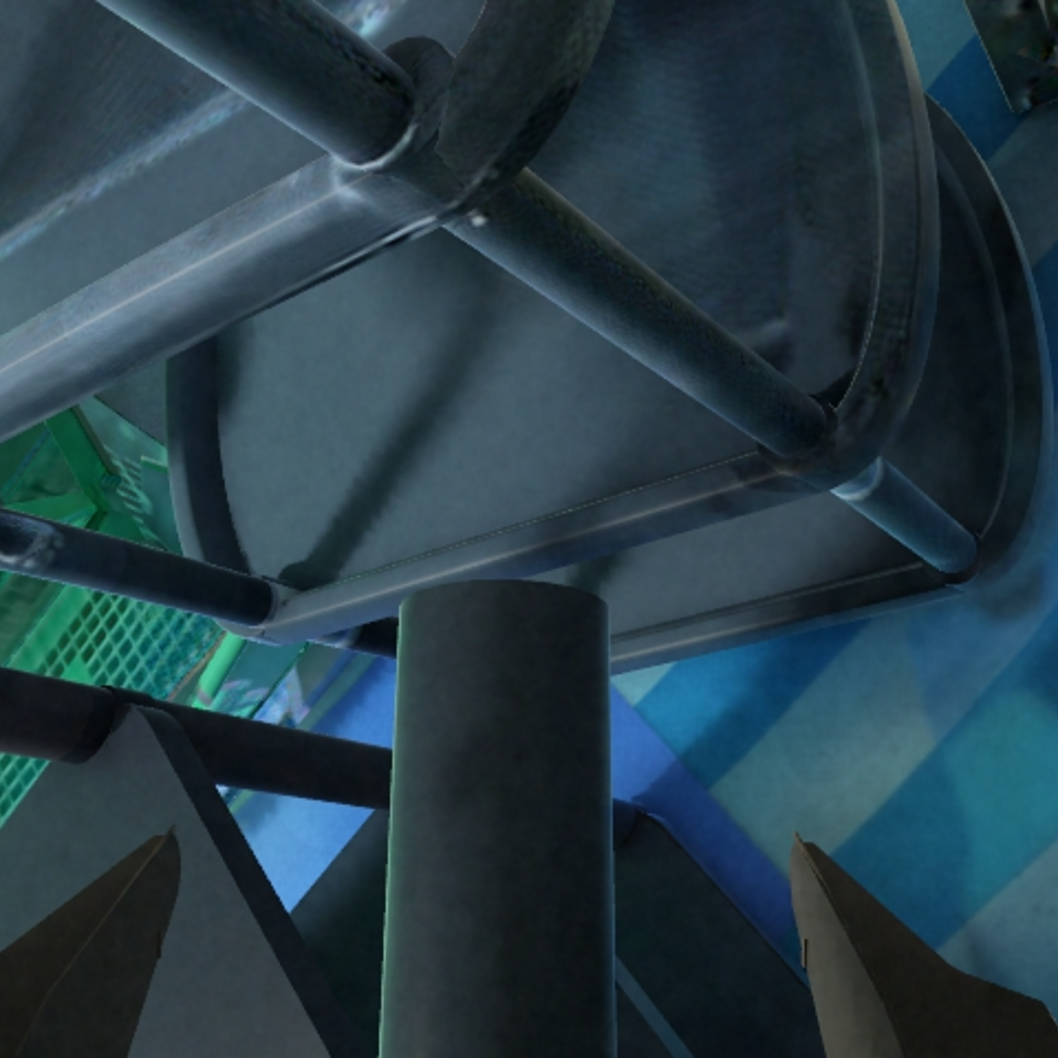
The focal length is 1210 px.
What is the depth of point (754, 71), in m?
0.54
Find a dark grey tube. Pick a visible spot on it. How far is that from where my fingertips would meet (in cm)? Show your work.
Where the fingertips would meet: pixel (481, 839), depth ≈ 13.1 cm
Dark grey tube: pixel (503, 871), depth ≈ 13.1 cm
Ahead = object depth - fingertip depth = 13.1 - 13.1 = 0.0 cm
Right of the fingertips ≈ 0.2 cm
Down from the fingertips ≈ 0.4 cm
Distance = √(ahead² + right² + down²) = √(0.0² + 0.2² + 0.4²) = 0.4 cm
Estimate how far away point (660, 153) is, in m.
0.56
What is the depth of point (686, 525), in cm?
50.8
